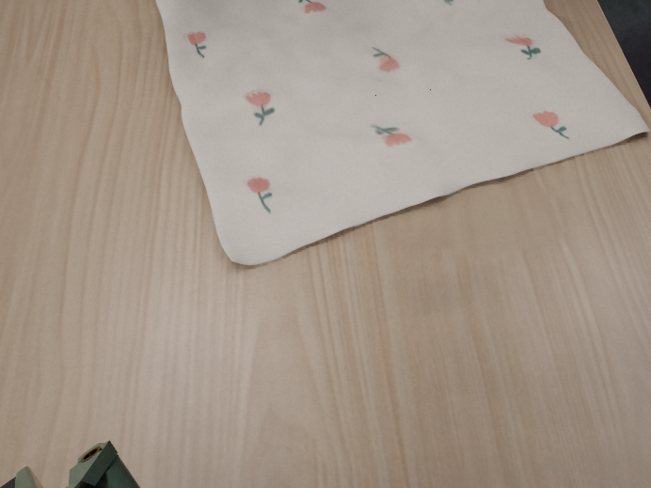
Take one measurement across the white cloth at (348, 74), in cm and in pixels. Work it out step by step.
Physical size ≈ 27.6 cm
Endpoints: (185, 130), (545, 8)
Size in pixels = sqrt((545 - 185)^2 + (130 - 8)^2) = 380 px
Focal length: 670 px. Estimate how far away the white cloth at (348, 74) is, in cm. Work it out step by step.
Distance = focal length * physical size / size in pixels = 670 * 27.6 / 380 = 48.7 cm
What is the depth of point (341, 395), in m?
0.336
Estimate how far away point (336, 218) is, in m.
0.390
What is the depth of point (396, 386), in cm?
33.7
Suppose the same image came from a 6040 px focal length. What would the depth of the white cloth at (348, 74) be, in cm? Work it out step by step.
Distance = focal length * physical size / size in pixels = 6040 * 27.6 / 380 = 438.7 cm
